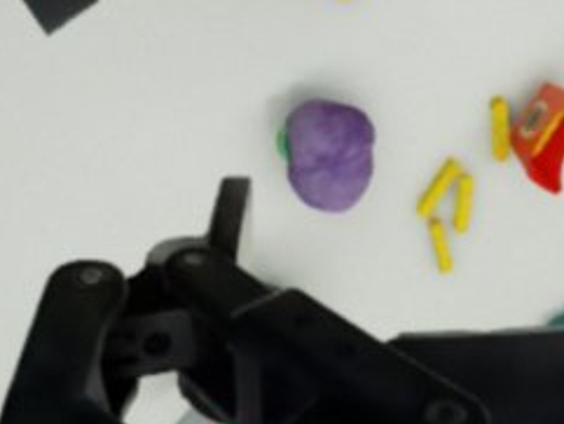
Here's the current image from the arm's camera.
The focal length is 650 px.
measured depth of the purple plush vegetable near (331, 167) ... 45 centimetres
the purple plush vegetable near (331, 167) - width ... 7 centimetres
